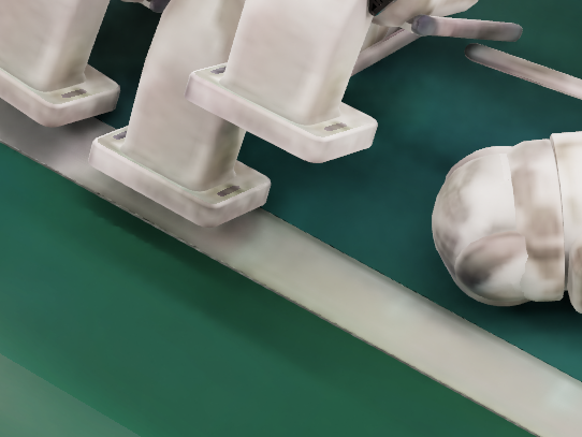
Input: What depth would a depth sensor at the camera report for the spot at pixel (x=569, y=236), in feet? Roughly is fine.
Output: 5 feet
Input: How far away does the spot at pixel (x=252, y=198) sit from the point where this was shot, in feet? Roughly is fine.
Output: 5 feet
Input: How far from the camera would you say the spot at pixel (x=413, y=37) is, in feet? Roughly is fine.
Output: 6 feet
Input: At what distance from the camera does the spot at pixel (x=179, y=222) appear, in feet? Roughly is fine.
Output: 5 feet
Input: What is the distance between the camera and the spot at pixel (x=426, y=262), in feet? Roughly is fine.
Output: 5 feet
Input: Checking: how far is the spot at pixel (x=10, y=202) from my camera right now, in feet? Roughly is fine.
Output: 5 feet
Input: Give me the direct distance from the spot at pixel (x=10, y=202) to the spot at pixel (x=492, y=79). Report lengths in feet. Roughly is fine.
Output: 1 foot
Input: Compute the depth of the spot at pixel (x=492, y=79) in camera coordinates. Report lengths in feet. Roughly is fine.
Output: 6 feet
